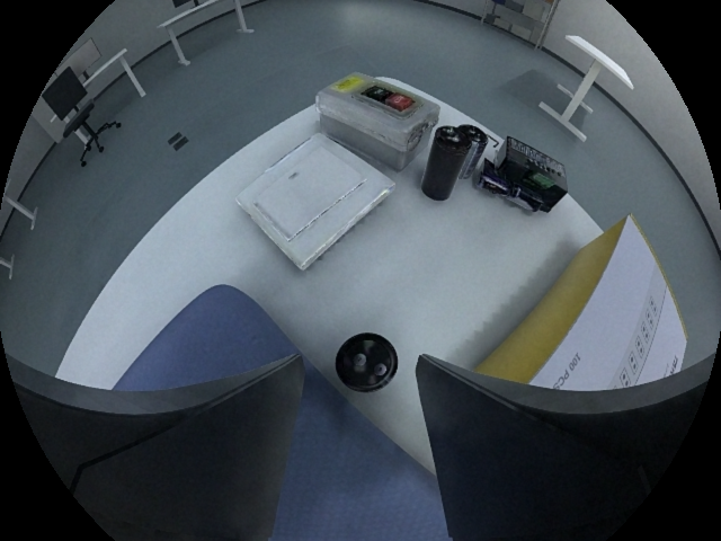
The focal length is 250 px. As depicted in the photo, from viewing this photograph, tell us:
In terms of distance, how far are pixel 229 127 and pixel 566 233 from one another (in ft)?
5.716

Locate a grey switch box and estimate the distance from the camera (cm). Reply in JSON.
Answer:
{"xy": [401, 123], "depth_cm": 16.7}

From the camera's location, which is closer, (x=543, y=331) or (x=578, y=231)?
(x=543, y=331)

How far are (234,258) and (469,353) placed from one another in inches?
7.51

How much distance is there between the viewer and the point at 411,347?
161mm

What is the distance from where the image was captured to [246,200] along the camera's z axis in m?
0.175

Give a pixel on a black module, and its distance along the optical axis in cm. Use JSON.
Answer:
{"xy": [515, 165], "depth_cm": 17.6}

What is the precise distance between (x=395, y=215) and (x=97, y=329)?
332 millimetres

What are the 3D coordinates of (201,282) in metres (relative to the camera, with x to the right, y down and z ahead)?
(-0.130, 0.010, 0.178)

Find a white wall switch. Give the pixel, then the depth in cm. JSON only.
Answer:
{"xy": [334, 180], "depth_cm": 17.6}

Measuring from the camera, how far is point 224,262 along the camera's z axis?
183 millimetres

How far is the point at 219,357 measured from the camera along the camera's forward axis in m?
0.119

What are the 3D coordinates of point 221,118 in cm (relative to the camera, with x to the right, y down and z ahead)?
(-95.5, -104.0, 132.5)

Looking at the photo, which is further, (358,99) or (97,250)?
(97,250)

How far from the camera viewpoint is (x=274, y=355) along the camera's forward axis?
12.2 centimetres

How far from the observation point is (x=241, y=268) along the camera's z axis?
7.13 inches

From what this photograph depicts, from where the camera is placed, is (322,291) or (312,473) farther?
(322,291)

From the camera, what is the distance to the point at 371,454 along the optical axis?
10.4 centimetres

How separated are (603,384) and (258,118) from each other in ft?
5.754

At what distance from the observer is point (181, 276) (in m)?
0.179
